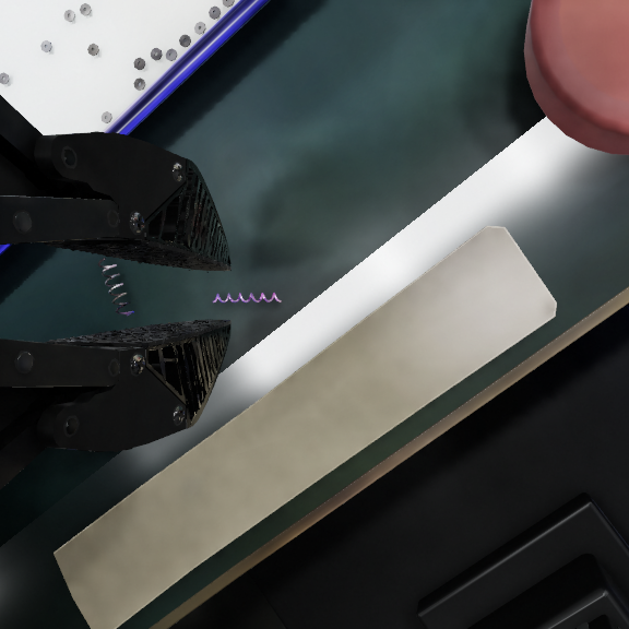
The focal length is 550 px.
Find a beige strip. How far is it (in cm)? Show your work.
Location: (340, 386)
Edge pixels: (70, 591), (530, 264)
Size in pixels = √((530 − 70)² + (591 − 264)²) = 564 px
Actual size ≈ 23.4 cm
Depth = focal length × actual size ÷ size in pixels = 550 × 23.4 ÷ 564 = 22.8 cm
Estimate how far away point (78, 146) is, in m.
0.110
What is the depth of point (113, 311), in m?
0.236
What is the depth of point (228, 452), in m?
0.223
